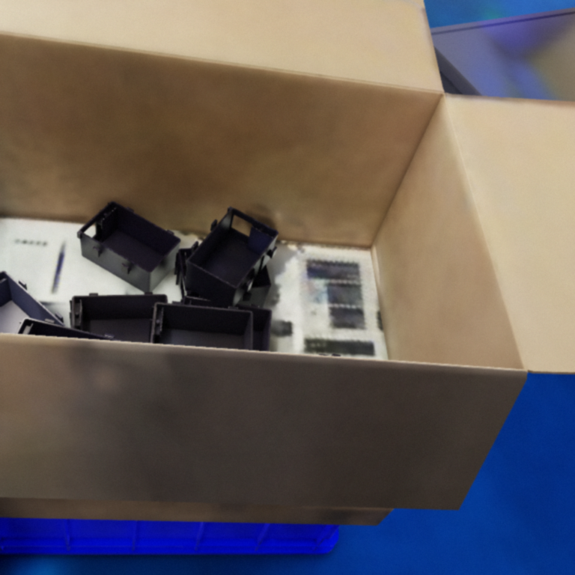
Question: How far off is the surface at (174, 210) from whoever took this picture?
Answer: approx. 101.1 cm

Question: ok so the surface at (359, 480) and the black housing near (226, 250), which one is further away from the camera in this shot
Answer: the black housing near (226, 250)

Question: between the surface at (433, 116) and the surface at (84, 357) which is further from camera
Answer: the surface at (433, 116)

Question: Depth-wise, which is further back, the surface at (392, 380) or the surface at (81, 245)?
Answer: the surface at (81, 245)

Question: How far is the surface at (141, 466) from me, looking through this camera?
Answer: approx. 63.5 cm

Question: Distance from the surface at (174, 210) to the black housing near (226, 250)?
Answer: approx. 11.5 cm

Question: Report the point-to-point distance between the surface at (81, 245) and the surface at (141, 466).
Answer: approx. 43.1 cm

